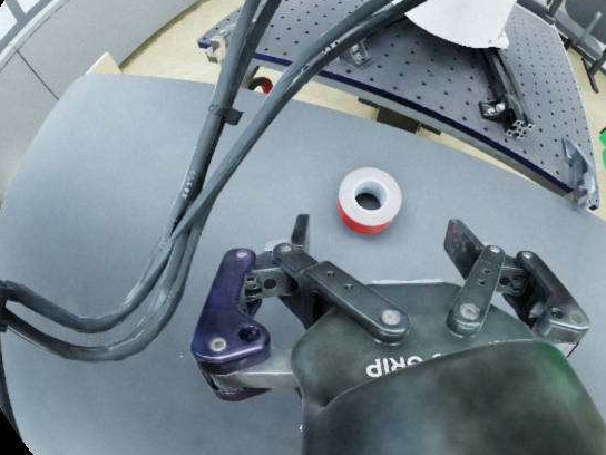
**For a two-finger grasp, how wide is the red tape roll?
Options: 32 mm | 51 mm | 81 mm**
51 mm

